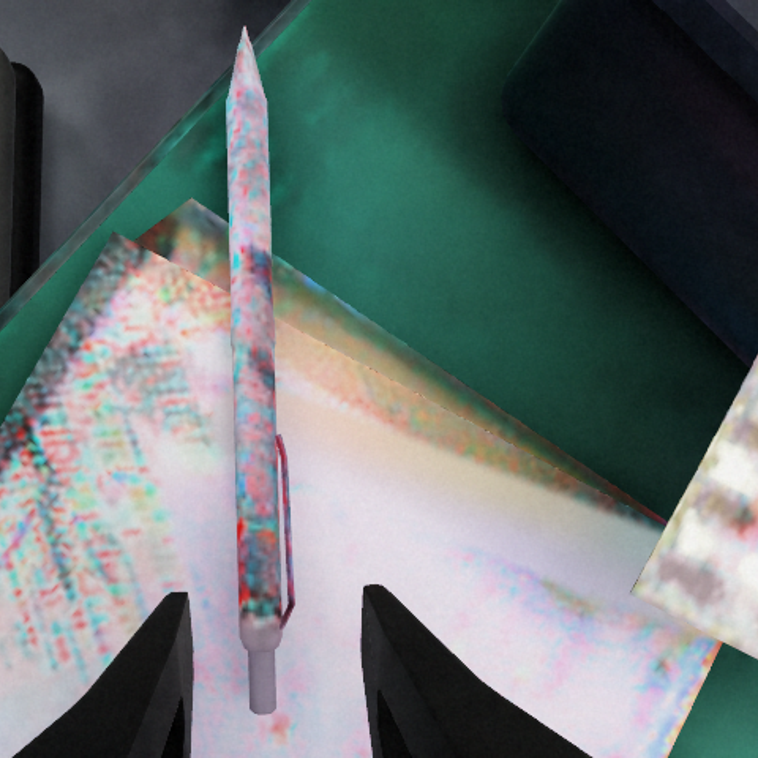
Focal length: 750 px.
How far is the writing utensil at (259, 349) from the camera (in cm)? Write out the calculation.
True span ~ 13.1 cm
Edges: (251, 45), (269, 713)
Span in pixels = sqrt((269 - 251)**2 + (713 - 45)**2) = 668 px
Distance from the camera = focal length * true span / span in pixels = 750 * 13.1 / 668 = 14.7 cm
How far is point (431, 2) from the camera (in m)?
0.169
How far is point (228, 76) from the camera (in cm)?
16.6
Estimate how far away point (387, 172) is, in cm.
16.5
